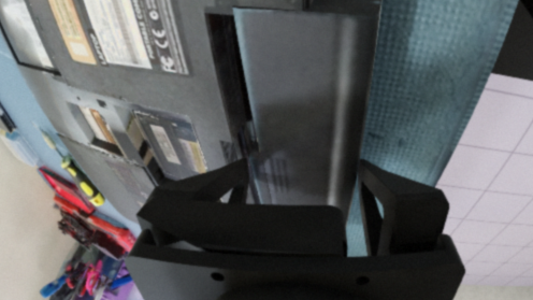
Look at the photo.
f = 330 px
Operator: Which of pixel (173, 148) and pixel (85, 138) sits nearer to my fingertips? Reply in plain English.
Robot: The closer one is pixel (173, 148).
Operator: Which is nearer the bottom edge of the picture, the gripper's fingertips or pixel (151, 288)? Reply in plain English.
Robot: Pixel (151, 288) is closer to the bottom edge than the gripper's fingertips.
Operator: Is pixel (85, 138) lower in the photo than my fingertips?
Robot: No.
